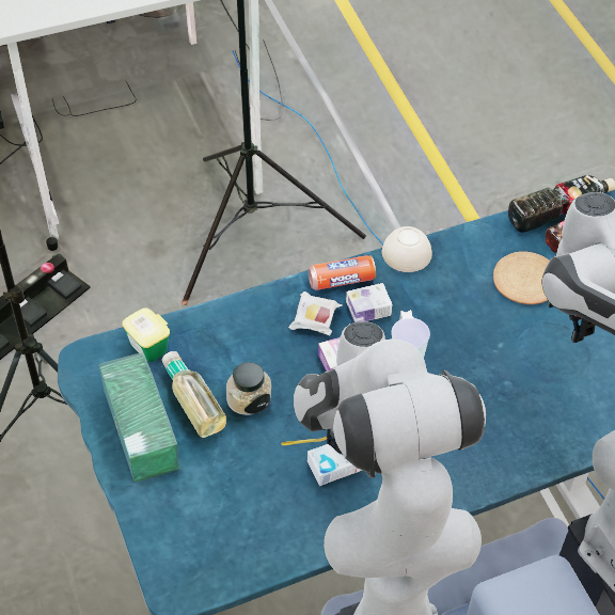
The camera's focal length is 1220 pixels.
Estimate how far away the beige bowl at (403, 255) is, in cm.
278.9
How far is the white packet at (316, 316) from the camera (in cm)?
271.9
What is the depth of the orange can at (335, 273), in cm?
276.8
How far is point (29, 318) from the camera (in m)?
3.697
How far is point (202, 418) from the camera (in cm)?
246.8
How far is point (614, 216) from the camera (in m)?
2.069
